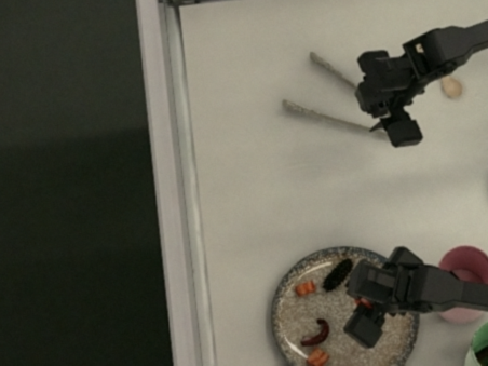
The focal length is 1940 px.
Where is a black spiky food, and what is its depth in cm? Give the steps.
Pixel: (335, 280)
Opposite edges: (325, 290), (351, 260)
Span in pixels = sqrt((351 - 325)^2 + (290 - 260)^2) = 40 px
True span: about 7.6 cm
Depth = focal length * true span / span in pixels = 1940 * 7.6 / 40 = 368.6 cm
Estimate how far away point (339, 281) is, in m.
3.622
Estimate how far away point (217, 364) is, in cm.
358.1
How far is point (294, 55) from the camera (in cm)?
382.2
